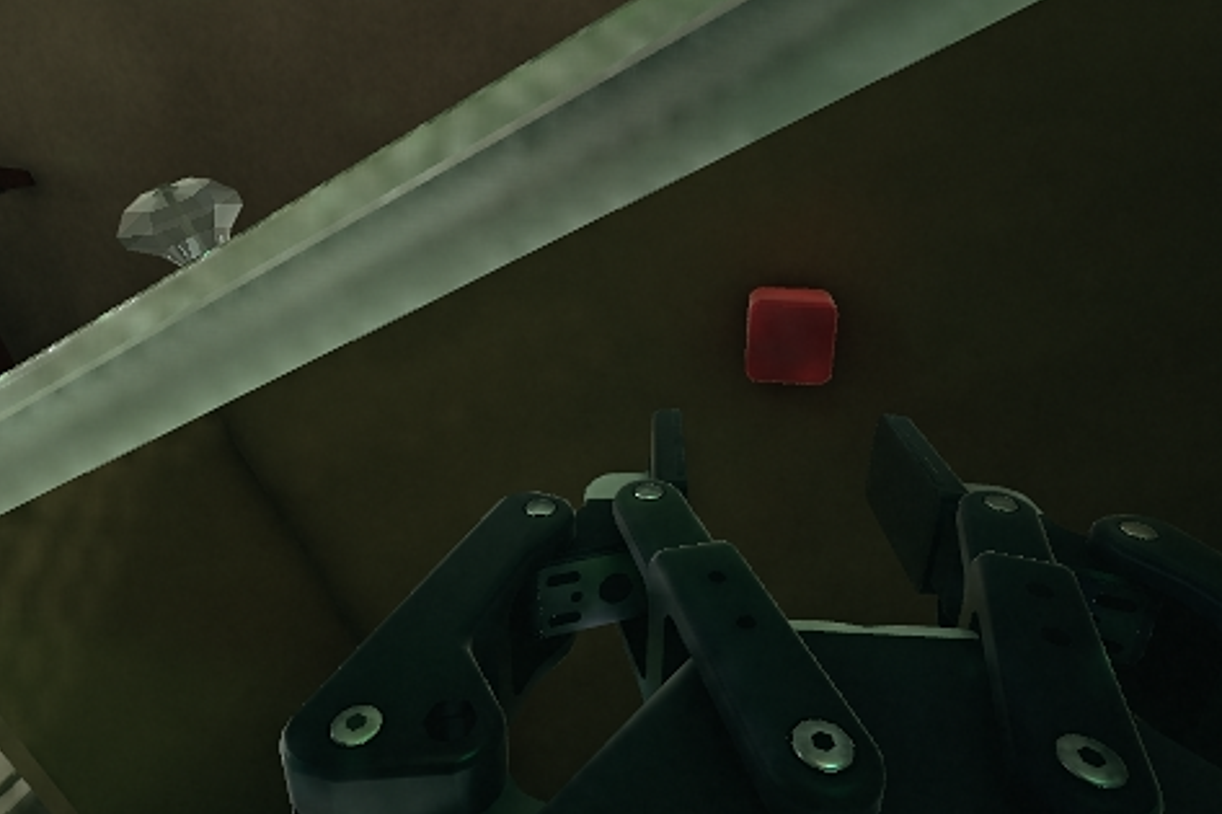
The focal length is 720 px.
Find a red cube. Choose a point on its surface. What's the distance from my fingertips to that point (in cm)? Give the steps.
Where the fingertips would meet: pixel (772, 448), depth ≈ 16.9 cm
Red cube: pixel (776, 334), depth ≈ 21.7 cm
Forward = object depth - fingertip depth = 21.7 - 16.9 = 4.8 cm
Right of the fingertips ≈ 1.3 cm
Down from the fingertips ≈ -3.0 cm
Straight-line distance = √(forward² + right² + down²) = √(4.8² + 1.3² + (-3.0)²) = 5.8 cm
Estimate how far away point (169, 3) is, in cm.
88.4
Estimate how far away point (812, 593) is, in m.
0.273
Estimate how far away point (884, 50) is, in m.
0.101
